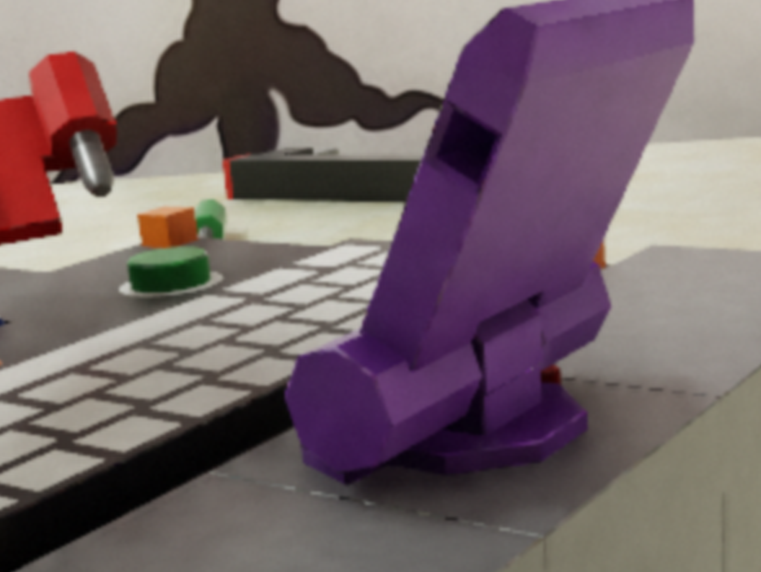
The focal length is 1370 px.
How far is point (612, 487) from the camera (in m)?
0.155
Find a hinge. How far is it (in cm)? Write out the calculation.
Position in the image: (485, 254)
Opposite edges: (419, 470), (549, 0)
Apparent size = sqrt((549 - 419)^2 + (470 - 0)^2) = 488 px
Actual size ≈ 5.6 cm
Depth = focal length * actual size / apparent size = 1370 * 5.6 / 488 = 15.7 cm
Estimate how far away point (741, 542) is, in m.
0.193
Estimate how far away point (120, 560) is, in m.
0.146
